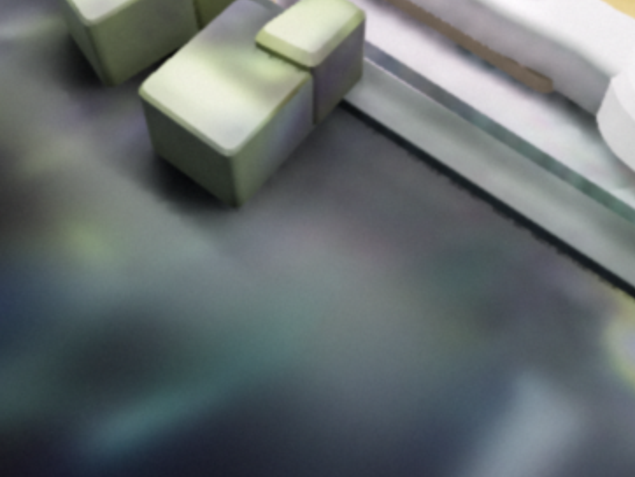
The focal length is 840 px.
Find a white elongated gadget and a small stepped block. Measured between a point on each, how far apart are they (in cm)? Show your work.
White elongated gadget: pixel (521, 21), depth ≈ 21.1 cm
Small stepped block: pixel (223, 100), depth ≈ 12.1 cm
Gap in the image plane ≈ 6.7 cm
Depth gap = 21.1 - 12.1 = 9.0 cm
Straight-line distance = √(gap in the image plane² + depth gap²) = √(6.7² + 9.0²) = 11.2 cm
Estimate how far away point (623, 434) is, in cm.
11.1
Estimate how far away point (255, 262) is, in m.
0.12
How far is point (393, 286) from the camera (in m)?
0.12
